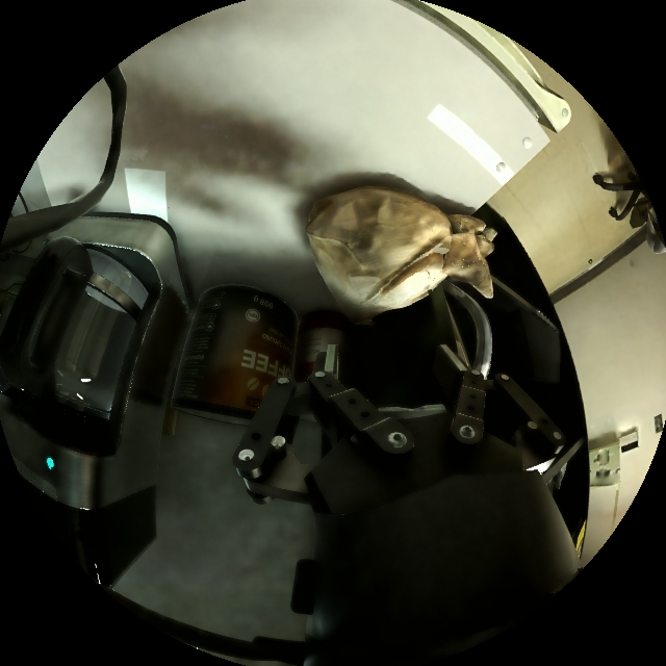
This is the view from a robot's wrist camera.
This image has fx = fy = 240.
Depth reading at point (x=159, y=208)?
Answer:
around 6.7 inches
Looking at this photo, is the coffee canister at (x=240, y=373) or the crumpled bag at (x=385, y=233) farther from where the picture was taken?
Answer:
the coffee canister
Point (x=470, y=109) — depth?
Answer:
around 3.6 inches
